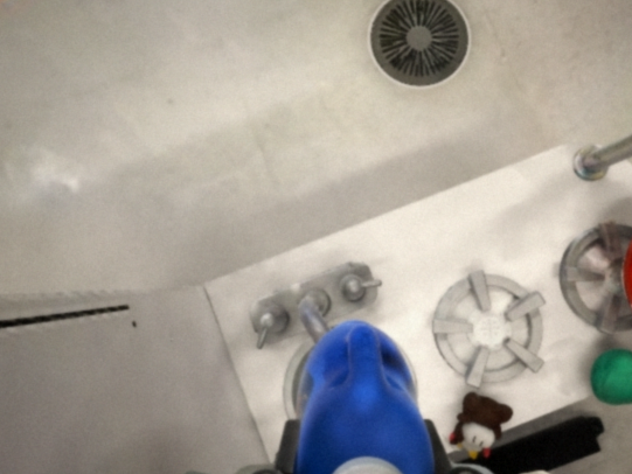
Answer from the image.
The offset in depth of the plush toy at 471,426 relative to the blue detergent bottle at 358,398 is 36.5 cm.
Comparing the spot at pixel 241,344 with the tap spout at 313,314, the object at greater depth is the spot at pixel 241,344.
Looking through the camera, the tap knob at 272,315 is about 48.9 cm away.
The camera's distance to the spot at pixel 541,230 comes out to 54.6 cm.
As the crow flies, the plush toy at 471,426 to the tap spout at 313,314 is 25.2 cm.
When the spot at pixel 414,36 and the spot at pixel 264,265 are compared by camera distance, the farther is the spot at pixel 414,36.
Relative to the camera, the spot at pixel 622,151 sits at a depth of 47.3 cm.
